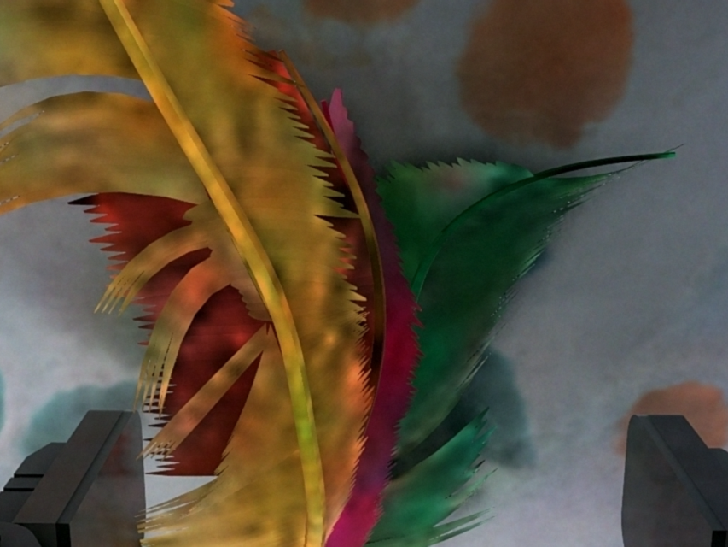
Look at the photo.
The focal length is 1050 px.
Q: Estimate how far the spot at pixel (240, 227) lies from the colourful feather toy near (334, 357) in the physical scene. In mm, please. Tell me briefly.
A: Roughly 26 millimeters in a straight line.
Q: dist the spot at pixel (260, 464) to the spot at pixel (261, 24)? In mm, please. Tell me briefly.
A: Just about 69 millimeters.
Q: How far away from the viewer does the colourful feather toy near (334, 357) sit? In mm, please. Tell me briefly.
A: That's 143 millimeters.
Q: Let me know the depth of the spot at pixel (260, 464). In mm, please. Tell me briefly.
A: The depth is 148 millimeters.
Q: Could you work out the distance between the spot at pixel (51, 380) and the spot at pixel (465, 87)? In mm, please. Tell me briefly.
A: Straight line: 94 millimeters.
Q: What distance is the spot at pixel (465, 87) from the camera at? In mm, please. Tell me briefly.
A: Looks like 172 millimeters.
